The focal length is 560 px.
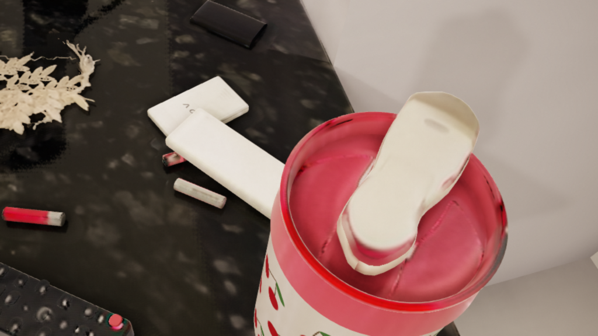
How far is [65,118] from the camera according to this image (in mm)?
487

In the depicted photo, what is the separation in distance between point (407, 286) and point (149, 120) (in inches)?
13.96

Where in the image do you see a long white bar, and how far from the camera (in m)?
(209, 139), 0.469 m

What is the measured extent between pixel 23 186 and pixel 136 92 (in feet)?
0.431

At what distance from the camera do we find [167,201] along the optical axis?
0.453 metres

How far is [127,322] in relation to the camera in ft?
1.213

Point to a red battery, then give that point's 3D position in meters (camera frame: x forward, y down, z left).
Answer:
(38,214), at (0.419, 0.035, 0.196)

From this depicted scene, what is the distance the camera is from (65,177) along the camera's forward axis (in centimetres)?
45.3

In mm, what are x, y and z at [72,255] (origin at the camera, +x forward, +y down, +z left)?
(415, 65, 169)

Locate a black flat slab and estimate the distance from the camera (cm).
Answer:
(210, 17), 57.8 cm

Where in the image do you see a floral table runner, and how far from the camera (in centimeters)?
(7, 112), 47.8 centimeters

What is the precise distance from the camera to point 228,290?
416 millimetres

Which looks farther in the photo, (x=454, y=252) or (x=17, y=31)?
(x=17, y=31)

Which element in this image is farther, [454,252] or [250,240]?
[250,240]

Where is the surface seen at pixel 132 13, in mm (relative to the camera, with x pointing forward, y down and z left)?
(577, -161, 173)

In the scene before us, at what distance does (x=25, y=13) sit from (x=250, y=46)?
22.5 cm

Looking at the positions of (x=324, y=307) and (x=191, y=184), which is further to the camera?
(x=191, y=184)

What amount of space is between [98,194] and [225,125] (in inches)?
4.67

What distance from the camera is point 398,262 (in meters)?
0.199

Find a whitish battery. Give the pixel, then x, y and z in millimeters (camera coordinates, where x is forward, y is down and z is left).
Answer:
[208, 196], at (449, 23, 73)

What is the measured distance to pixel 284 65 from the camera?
56.3 centimetres

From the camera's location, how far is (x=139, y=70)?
0.532m
